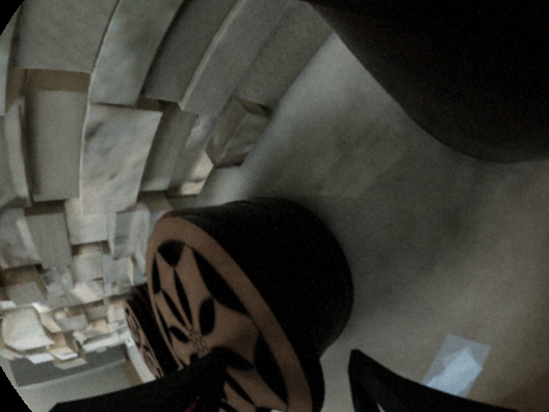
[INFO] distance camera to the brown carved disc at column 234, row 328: 7.9cm
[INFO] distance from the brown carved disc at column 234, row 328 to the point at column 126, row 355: 187.3cm
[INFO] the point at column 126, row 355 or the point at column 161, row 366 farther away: the point at column 126, row 355
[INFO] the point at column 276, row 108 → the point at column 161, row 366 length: 28.8cm
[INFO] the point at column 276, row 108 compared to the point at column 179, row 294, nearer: the point at column 179, row 294
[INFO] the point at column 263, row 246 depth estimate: 10.6cm
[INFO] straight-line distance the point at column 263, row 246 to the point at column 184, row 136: 11.6cm
